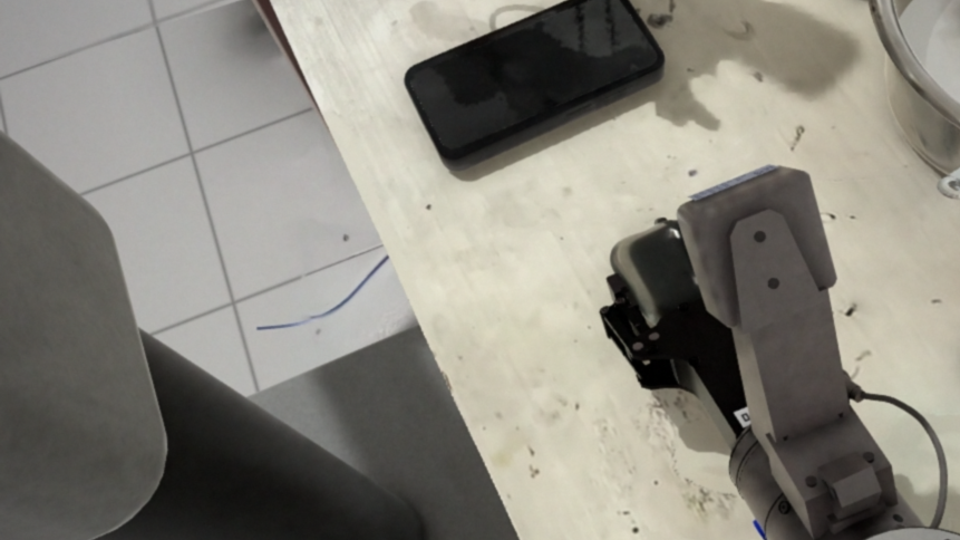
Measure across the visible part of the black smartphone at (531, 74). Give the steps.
Physical span ≈ 16.4 cm
Endpoints: (422, 124), (645, 24)
Span in the image = √((645 − 422)² + (124 − 24)²) = 244 px
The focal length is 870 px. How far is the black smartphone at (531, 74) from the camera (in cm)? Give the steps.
Distance = focal length × physical span / span in the image = 870 × 16.4 / 244 = 58.5 cm
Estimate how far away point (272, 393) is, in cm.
106.1
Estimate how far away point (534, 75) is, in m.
0.576
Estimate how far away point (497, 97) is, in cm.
57.2
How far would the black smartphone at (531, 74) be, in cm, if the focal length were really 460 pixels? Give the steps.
Distance = focal length × physical span / span in the image = 460 × 16.4 / 244 = 30.9 cm
